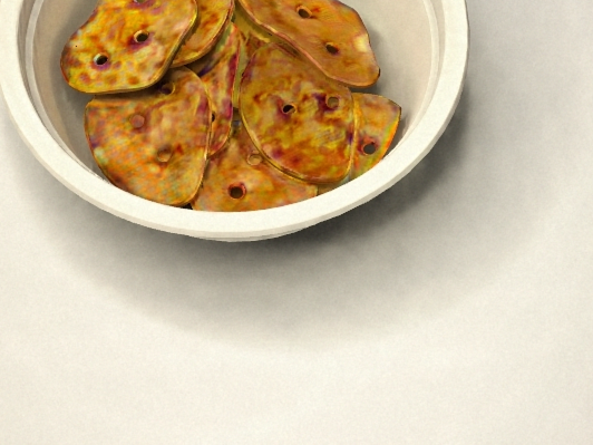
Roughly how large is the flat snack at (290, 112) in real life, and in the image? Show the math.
Real size ≈ 4.7 cm
Edges: (241, 77), (352, 156)
Size in the image = √((352 − 241)² + (156 − 77)²) = 136 px
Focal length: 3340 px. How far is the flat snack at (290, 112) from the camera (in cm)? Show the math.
Depth = focal length × real size ÷ size in the image = 3340 × 4.7 ÷ 136 = 115.4 cm
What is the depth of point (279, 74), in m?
1.116
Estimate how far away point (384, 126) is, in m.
1.108
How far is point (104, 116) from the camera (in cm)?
110.8
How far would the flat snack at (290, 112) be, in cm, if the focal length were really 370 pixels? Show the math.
Depth = focal length × real size ÷ size in the image = 370 × 4.7 ÷ 136 = 12.8 cm
